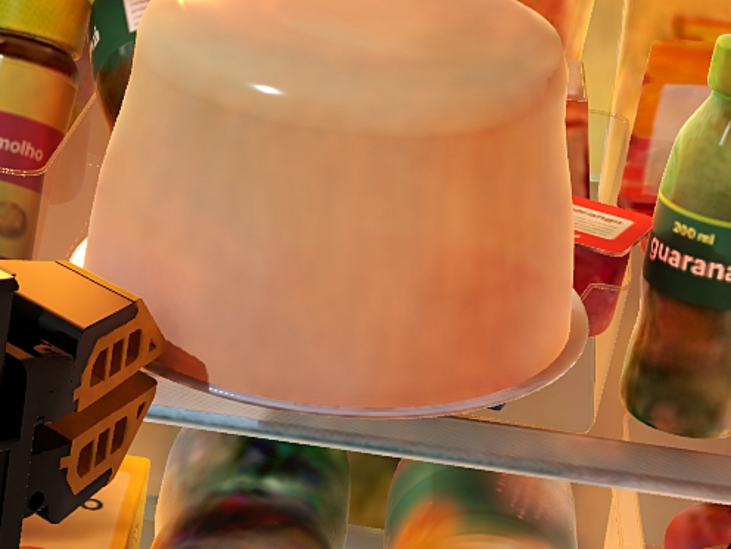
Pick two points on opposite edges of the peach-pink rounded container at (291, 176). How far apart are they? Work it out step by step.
Real span: about 14.7 cm
Edges: (103, 161), (571, 200)
Span in pixels = sqrt((571 - 103)^2 + (200 - 161)^2) = 470 px
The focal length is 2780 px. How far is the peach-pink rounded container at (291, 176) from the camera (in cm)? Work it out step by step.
Depth = focal length * real span / span in pixels = 2780 * 14.7 / 470 = 86.9 cm
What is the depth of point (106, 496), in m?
1.259
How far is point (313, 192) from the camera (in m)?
0.822
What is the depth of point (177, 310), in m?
0.846
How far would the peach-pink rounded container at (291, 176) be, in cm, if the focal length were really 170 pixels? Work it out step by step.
Depth = focal length * real span / span in pixels = 170 * 14.7 / 470 = 5.3 cm
